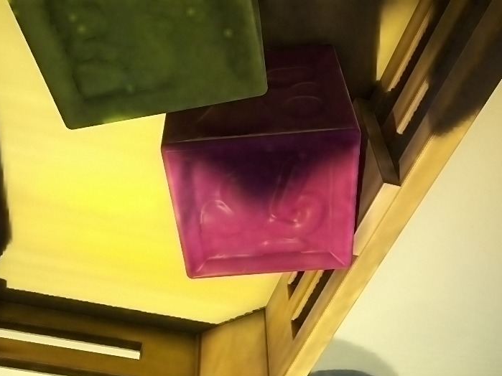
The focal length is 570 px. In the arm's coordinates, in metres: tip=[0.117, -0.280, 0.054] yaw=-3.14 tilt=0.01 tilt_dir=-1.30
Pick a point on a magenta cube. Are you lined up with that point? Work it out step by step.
Magenta cube: at (258, 211)
Going straight down, the gripper lands at: (184, 178)
Gap right in the picture ≈ 0.022 m
Gap up in the picture ≈ -0.012 m
Picture right, in the arm's axes = (cos(yaw), sin(yaw)) = (cos(-3.14), sin(-3.14)) = (-1.000, -0.002)
Picture up, in the arm's axes = (-sin(yaw), cos(yaw)) = (0.002, -1.000)
Move = gap right × picture right + gap up × picture up = 0.022 × (-1.000, -0.002) + (-0.012) × (0.002, -1.000) = (-0.022, 0.012) m
Target = tip + move = (0.117, -0.280) + (-0.022, 0.012) = (0.095, -0.268) m
Distance to move = √((-0.022)² + 0.012²) = 0.025 m
Lined up (within 0.02 m)? 0.025 ≥ 0.02, so no
